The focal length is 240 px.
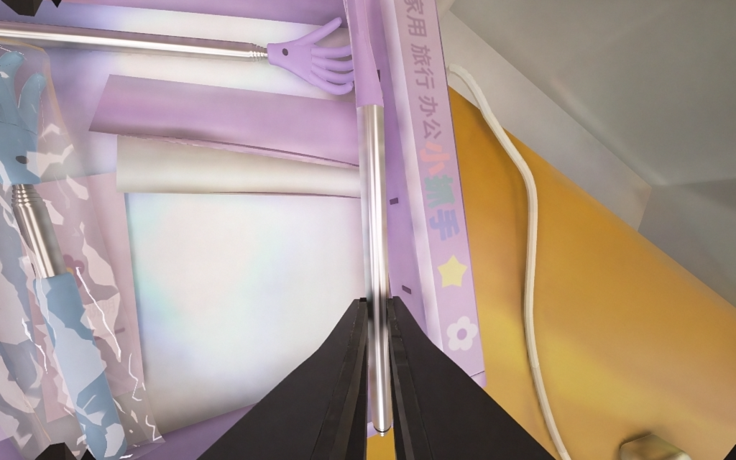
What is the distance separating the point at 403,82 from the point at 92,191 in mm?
187

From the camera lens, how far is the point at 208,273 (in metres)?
0.156

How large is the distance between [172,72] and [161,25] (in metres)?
0.028

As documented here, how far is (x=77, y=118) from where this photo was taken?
0.137 meters

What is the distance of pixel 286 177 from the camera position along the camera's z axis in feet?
0.543

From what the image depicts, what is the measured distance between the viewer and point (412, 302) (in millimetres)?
159

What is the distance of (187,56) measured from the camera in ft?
0.480

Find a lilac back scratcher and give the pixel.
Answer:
(369, 148)

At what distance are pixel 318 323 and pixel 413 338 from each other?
130mm

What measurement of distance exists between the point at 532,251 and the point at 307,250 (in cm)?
20.2

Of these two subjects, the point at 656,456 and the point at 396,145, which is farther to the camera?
the point at 656,456

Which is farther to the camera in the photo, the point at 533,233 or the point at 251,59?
the point at 533,233

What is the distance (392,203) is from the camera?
0.161 meters

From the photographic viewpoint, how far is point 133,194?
0.144 meters

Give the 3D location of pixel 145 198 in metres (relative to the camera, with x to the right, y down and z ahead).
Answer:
(-0.134, -0.019, 0.146)

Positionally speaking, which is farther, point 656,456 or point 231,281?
point 656,456

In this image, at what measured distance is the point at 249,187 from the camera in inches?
6.25

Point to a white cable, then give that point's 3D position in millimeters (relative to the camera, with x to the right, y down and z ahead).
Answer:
(524,170), at (139, -53, 216)

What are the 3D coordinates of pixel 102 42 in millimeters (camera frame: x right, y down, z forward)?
(-145, -102, 132)
